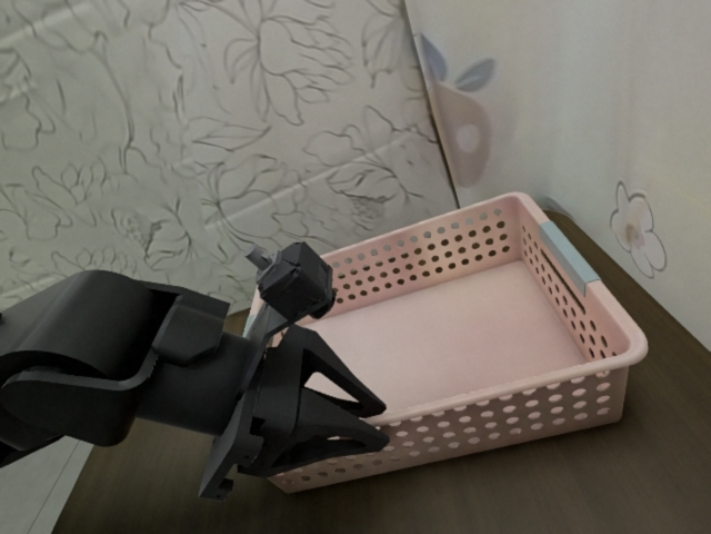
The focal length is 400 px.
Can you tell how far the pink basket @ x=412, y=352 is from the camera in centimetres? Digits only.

39

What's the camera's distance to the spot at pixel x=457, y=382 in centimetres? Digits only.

35

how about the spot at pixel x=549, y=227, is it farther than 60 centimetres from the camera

no

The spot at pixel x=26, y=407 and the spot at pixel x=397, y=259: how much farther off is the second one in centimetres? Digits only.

25

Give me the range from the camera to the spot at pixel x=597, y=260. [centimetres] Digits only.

40

